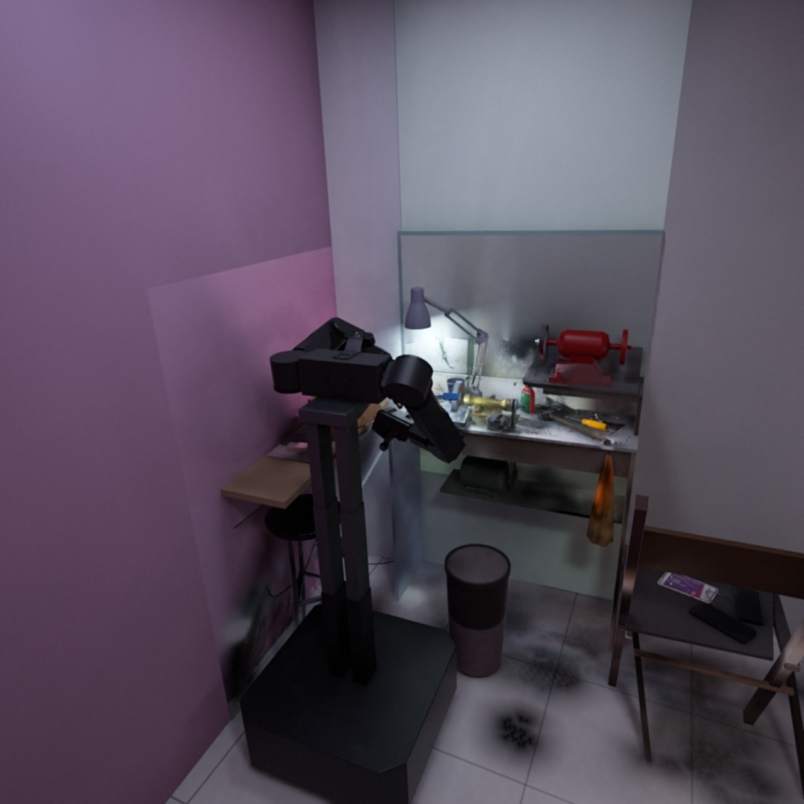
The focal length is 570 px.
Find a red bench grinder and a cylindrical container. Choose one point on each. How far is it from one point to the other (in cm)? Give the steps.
Red bench grinder: at (580, 365), depth ≈ 212.4 cm
Cylindrical container: at (468, 588), depth ≈ 207.6 cm
Difference in the image plane ≈ 91.8 cm
Depth difference = 212.4 − 207.6 = 4.8 cm
Distance = √(difference in the image plane² + depth difference²) = √(91.8² + 4.8²) = 91.9 cm
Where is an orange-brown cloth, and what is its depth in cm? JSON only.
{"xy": [598, 534], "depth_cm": 218.4}
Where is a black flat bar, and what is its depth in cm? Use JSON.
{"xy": [741, 637], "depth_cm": 170.4}
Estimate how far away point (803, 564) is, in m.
1.382
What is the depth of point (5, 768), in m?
1.315
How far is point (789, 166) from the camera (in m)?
1.843
